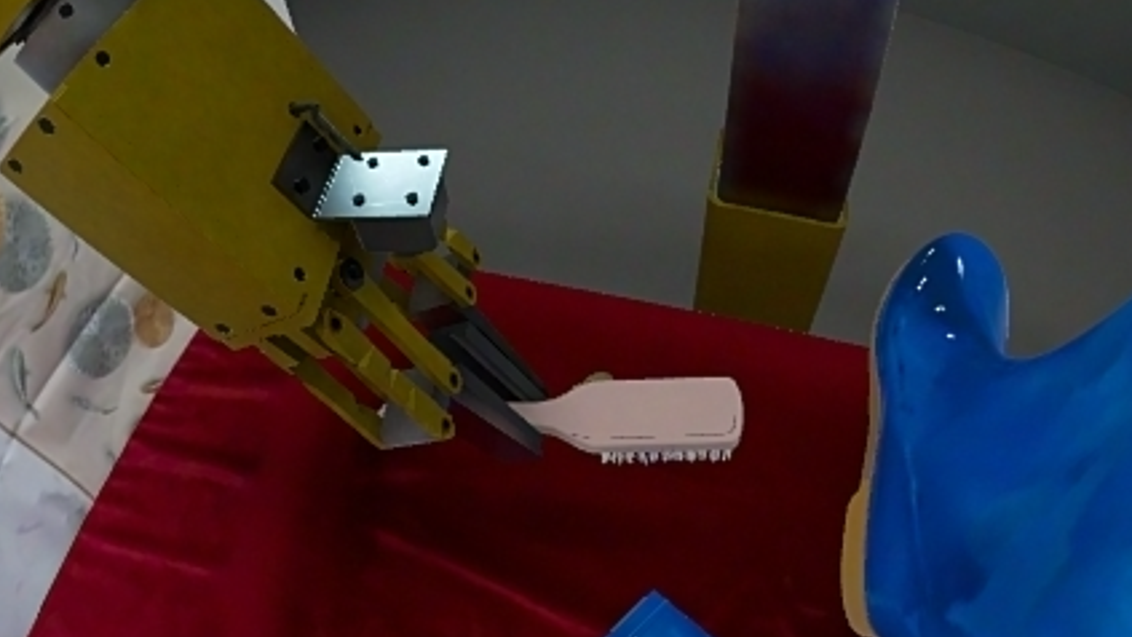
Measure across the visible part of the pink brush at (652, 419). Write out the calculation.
True span ≈ 9.5 cm
Edges: (529, 424), (743, 417)
Apparent span = √((743 − 529)² + (424 − 417)²) = 214 px
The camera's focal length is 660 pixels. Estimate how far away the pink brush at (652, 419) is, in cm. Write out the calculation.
Distance from the camera = focal length × true span ÷ apparent span = 660 × 9.5 ÷ 214 = 29.3 cm
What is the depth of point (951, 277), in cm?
31.2
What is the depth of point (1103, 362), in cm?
17.3
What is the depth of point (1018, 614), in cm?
15.4
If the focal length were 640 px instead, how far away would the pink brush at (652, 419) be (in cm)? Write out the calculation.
Distance from the camera = focal length × true span ÷ apparent span = 640 × 9.5 ÷ 214 = 28.4 cm
